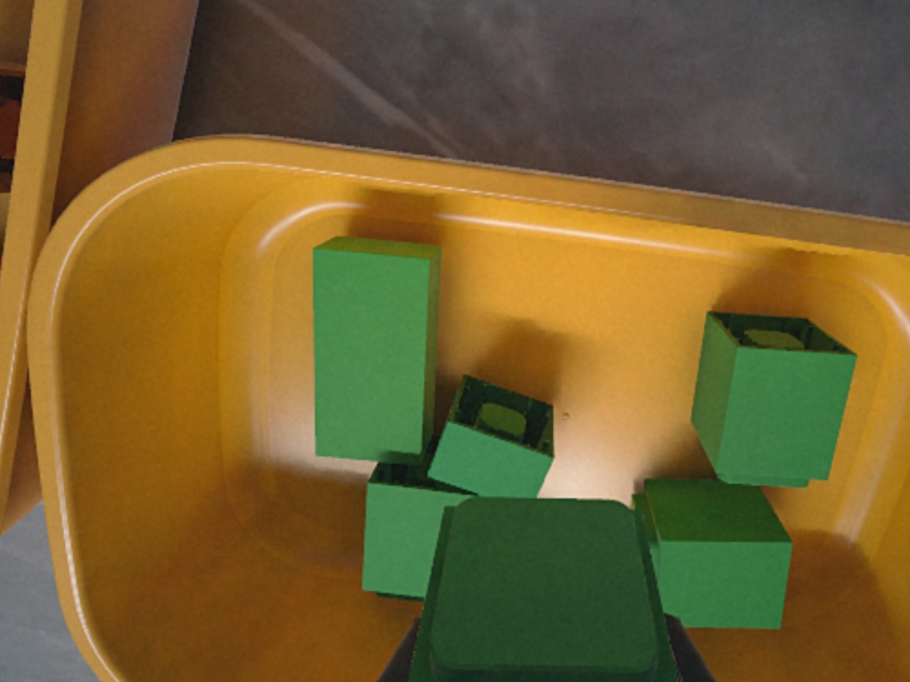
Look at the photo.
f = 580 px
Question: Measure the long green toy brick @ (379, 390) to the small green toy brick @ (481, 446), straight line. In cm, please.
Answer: around 3.4 cm

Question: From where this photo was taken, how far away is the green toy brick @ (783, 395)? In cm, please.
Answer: around 15.7 cm

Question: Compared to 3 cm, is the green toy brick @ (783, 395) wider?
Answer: yes

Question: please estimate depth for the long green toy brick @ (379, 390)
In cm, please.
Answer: around 16.9 cm

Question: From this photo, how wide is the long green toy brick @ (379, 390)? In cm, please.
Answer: around 3.5 cm

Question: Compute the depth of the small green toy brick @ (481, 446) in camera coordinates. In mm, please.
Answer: around 163 mm

